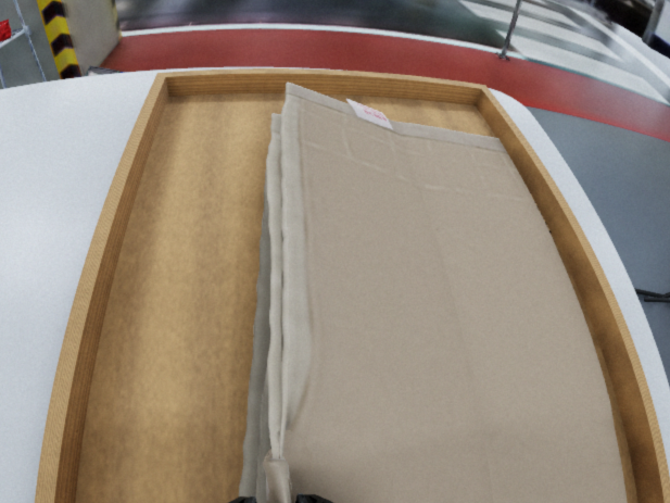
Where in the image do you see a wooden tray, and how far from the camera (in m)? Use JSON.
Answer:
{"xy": [117, 203], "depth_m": 0.165}

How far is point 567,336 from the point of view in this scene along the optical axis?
0.166 metres

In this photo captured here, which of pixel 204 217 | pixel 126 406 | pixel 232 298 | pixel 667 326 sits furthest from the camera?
pixel 667 326

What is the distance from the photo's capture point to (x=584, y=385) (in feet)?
0.495

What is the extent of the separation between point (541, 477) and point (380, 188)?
147 millimetres

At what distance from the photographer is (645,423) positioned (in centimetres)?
13.4

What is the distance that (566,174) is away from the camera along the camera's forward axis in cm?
27.5

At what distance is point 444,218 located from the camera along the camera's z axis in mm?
196

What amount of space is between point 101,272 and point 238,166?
0.331ft

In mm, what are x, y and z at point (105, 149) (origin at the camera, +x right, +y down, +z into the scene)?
(-152, -69, 223)

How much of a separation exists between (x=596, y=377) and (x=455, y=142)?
0.166 meters

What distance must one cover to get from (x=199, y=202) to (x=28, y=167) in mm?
141

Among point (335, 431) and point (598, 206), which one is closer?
point (335, 431)

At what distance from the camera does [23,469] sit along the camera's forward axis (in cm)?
10.6

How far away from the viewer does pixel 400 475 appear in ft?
0.340

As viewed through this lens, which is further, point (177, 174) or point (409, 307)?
point (177, 174)

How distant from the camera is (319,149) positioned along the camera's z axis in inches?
7.23

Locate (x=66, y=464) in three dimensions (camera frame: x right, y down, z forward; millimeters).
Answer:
(-90, 78, 100)
